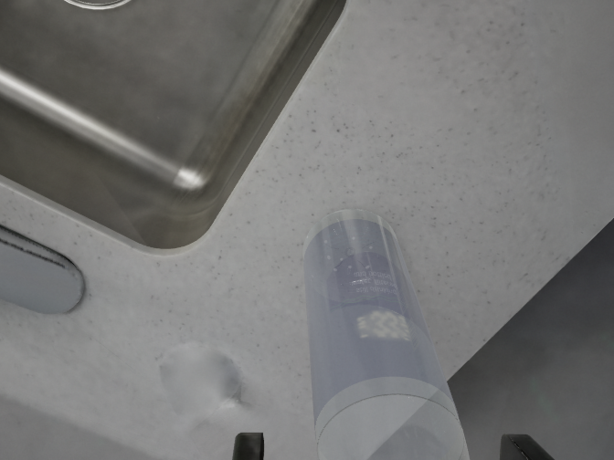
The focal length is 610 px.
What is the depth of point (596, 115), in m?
0.413
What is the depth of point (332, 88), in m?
0.409
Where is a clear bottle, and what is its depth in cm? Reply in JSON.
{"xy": [406, 436], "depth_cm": 26.1}
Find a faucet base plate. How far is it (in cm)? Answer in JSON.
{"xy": [36, 277], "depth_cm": 47.8}
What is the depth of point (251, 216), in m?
0.460
